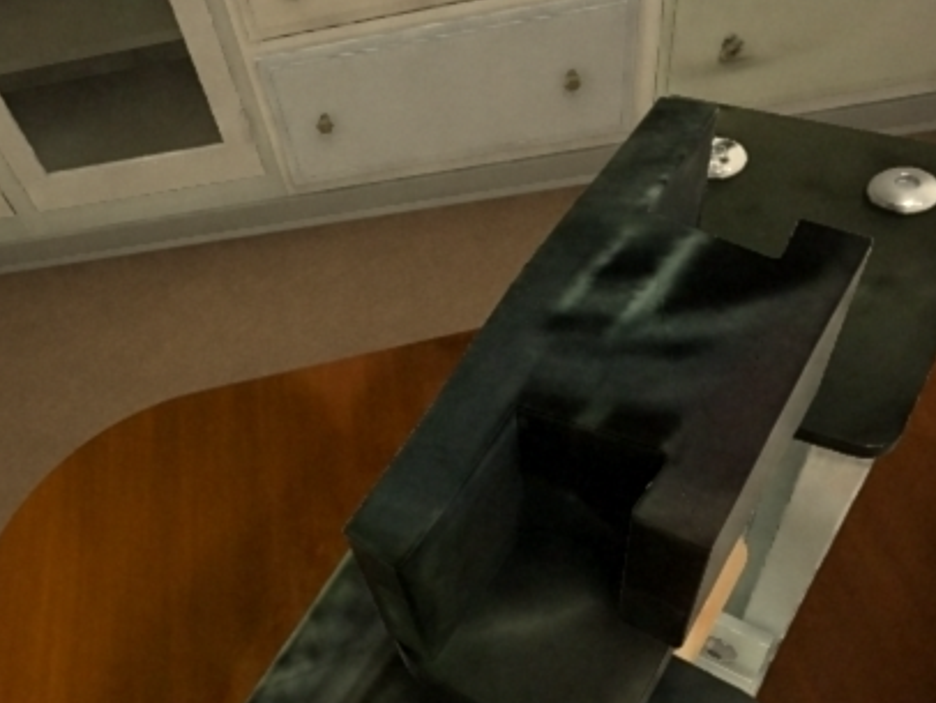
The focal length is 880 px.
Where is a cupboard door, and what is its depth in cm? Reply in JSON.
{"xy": [107, 56], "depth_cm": 154.5}
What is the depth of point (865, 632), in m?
0.401
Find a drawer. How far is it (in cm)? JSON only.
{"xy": [462, 116], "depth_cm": 159.4}
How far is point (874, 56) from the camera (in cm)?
149.1
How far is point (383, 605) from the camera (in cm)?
13.6
